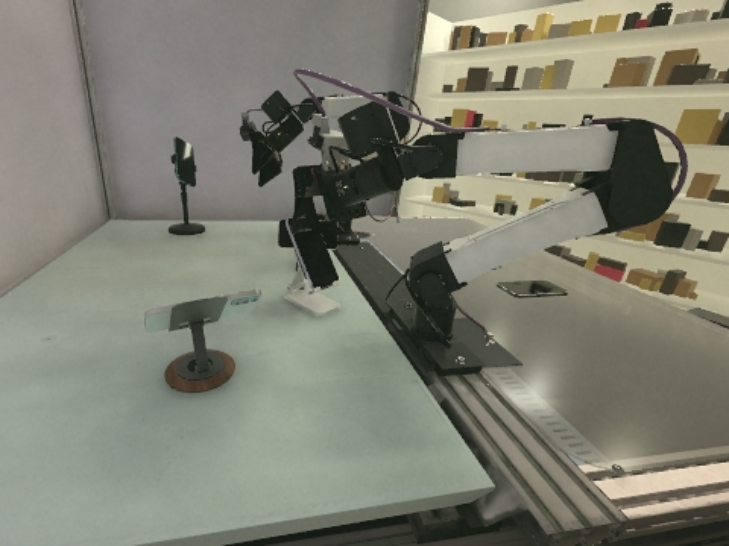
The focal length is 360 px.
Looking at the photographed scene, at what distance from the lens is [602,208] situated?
0.503 meters

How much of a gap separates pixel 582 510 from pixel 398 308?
386 millimetres

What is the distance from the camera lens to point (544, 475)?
40.8 cm

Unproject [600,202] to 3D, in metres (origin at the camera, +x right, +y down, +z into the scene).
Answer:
(0.291, -0.089, 0.500)

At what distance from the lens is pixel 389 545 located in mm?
365

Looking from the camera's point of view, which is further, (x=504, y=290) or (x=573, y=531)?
(x=504, y=290)

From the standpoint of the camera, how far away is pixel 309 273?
660mm

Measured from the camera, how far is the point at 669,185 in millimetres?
474

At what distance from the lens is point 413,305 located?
715mm

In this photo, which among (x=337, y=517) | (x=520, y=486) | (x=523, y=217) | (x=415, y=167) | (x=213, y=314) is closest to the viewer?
(x=337, y=517)

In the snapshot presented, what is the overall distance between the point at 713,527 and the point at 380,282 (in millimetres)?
579

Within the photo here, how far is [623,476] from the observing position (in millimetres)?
422

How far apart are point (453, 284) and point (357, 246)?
55.3 cm

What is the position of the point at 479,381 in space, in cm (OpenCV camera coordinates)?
(15.8, 15.4, 54.2)

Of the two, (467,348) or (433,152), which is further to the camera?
(467,348)

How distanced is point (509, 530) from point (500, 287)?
0.554 m

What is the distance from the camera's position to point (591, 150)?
19.10 inches
